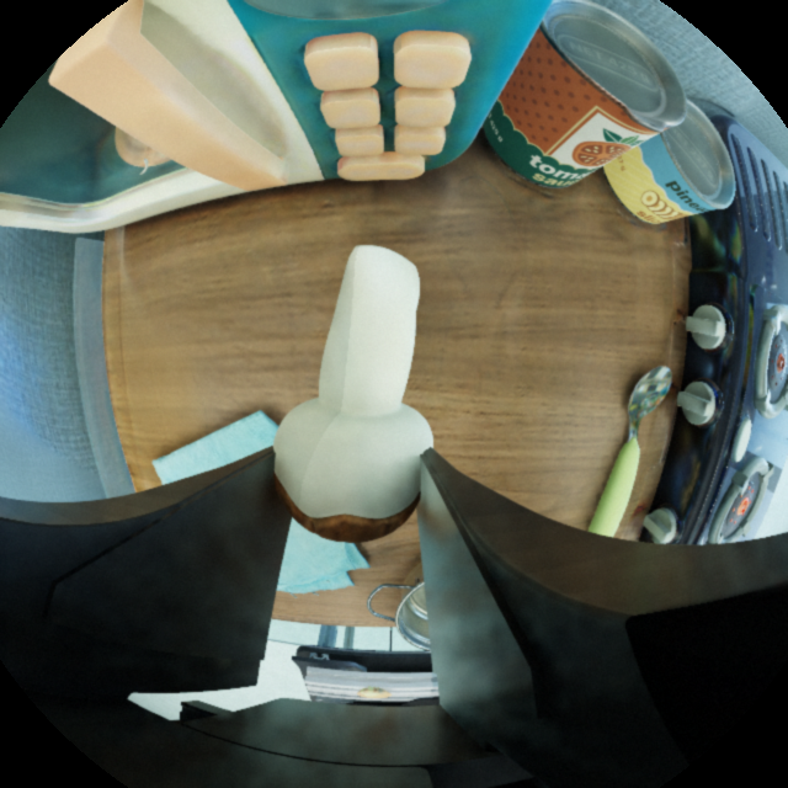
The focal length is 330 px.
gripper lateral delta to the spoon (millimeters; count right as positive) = +158
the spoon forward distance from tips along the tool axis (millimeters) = 23
